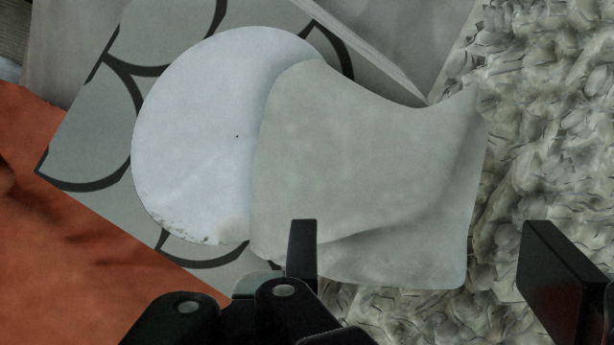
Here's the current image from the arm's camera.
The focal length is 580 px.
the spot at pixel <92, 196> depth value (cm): 22.3
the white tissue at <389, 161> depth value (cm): 18.9
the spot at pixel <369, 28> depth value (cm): 31.8
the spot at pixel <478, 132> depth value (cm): 18.4
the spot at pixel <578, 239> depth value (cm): 22.4
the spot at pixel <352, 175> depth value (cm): 19.3
